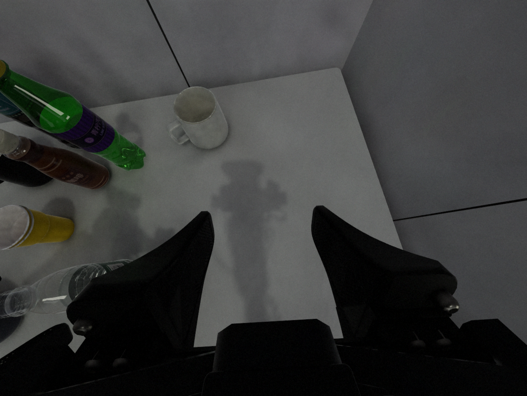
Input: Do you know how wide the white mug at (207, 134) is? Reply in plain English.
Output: Probably around 10.2cm.
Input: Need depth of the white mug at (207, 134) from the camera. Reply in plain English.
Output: 36.8cm.
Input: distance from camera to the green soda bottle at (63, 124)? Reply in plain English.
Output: 24.9cm from the camera.
